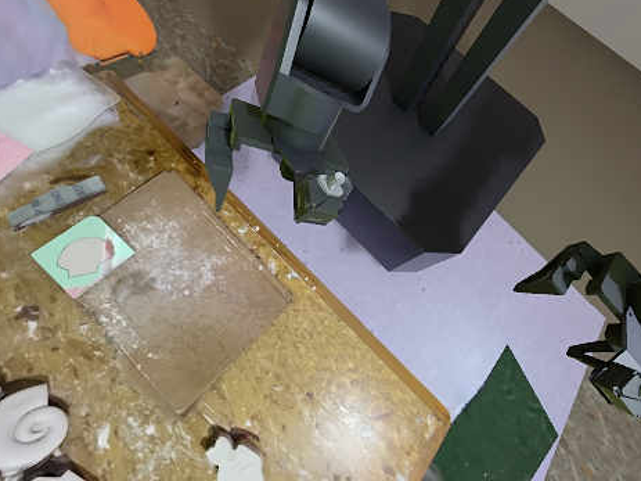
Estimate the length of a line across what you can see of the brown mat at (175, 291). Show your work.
Real span: about 28.6 cm
Edges: (100, 212), (237, 357)
Span in the image = sqrt((237 - 100)^2 + (357 - 212)^2) = 199 px
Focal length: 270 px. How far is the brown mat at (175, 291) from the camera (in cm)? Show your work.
Depth = focal length * real span / span in the image = 270 * 28.6 / 199 = 38.8 cm
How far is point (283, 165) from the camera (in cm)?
23.5
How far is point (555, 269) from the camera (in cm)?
27.2
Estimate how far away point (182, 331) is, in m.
0.361
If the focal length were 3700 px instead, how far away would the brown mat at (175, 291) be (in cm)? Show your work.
Depth = focal length * real span / span in the image = 3700 * 28.6 / 199 = 531.8 cm
